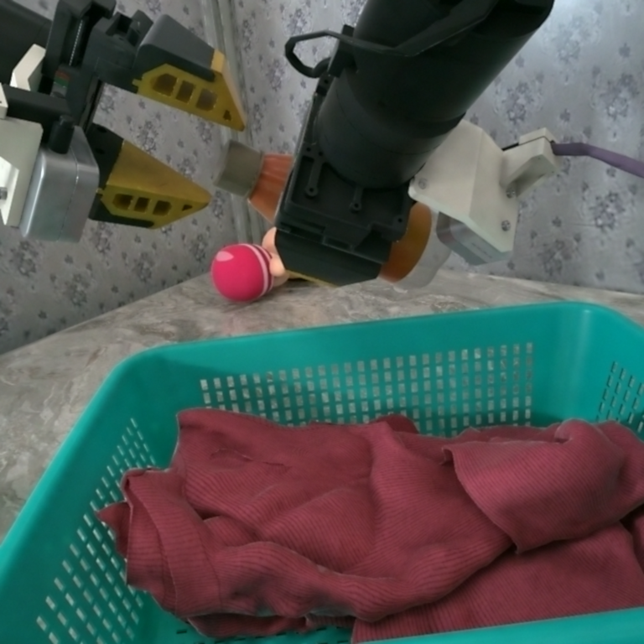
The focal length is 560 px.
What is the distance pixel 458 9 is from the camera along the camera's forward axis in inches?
6.85

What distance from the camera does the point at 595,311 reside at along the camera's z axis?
39.3 centimetres

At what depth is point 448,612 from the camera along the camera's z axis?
0.273 metres

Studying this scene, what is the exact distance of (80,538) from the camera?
27.4cm

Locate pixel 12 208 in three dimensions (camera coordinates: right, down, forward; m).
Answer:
(-0.133, -0.049, 0.241)

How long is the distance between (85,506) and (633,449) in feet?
0.971

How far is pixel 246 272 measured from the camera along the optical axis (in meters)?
0.750

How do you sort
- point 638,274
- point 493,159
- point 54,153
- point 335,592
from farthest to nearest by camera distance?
1. point 638,274
2. point 493,159
3. point 335,592
4. point 54,153

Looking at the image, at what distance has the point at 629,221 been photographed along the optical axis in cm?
67.5

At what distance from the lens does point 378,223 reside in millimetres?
269

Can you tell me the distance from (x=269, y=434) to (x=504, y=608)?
16.2cm

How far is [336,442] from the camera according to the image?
352 millimetres

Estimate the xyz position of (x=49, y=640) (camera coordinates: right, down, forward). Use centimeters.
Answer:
(-11.2, 13.1, 23.2)

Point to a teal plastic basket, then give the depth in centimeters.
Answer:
(171, 378), 40.3 centimeters

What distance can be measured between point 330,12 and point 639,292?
57.6 centimetres

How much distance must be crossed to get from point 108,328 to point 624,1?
71.9cm

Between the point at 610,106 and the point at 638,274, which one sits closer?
the point at 610,106

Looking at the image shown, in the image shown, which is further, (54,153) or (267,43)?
(267,43)
